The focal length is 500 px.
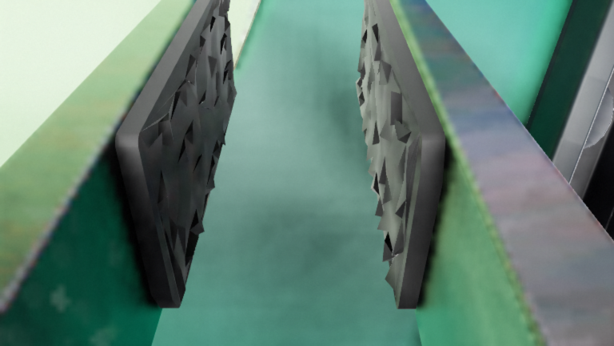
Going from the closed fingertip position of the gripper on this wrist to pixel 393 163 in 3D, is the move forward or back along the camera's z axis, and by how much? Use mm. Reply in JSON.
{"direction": "back", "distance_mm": 36}

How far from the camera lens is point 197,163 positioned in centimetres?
6.2

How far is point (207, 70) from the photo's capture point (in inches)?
2.68

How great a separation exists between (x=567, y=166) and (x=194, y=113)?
3.97 inches

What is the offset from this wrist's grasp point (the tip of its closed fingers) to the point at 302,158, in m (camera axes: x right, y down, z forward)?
(0.001, 0.019, 0.058)

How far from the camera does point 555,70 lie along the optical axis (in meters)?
0.137

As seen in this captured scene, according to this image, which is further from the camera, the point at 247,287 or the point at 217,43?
the point at 247,287

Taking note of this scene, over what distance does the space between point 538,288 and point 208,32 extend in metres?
0.055

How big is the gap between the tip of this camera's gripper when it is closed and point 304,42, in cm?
5.6

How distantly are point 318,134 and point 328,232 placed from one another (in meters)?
0.029

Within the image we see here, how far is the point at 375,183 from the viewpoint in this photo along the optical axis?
67 millimetres

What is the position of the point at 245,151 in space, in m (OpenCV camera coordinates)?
(-0.018, -0.006, 0.147)

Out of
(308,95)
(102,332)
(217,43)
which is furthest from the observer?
(308,95)

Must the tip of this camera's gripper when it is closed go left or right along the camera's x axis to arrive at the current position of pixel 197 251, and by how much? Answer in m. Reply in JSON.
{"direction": "left", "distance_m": 0.031}

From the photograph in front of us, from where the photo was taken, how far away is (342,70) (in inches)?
5.68

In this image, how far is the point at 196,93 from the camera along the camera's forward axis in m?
0.062

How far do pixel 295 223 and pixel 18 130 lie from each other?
0.084 m

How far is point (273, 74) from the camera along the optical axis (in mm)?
145

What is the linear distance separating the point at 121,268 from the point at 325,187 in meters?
0.107

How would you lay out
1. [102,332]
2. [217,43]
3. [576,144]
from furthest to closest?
[576,144]
[217,43]
[102,332]

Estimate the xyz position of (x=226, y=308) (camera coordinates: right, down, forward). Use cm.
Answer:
(-2.4, 4.1, 15.2)

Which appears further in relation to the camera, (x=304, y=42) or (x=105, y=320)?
(x=304, y=42)

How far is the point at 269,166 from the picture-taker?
0.148 meters

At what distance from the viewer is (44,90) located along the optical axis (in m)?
0.142

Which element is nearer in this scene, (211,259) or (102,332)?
(102,332)

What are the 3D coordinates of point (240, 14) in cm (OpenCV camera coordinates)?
(-1.9, -4.4, 14.0)

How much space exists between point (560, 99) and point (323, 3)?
0.225 feet
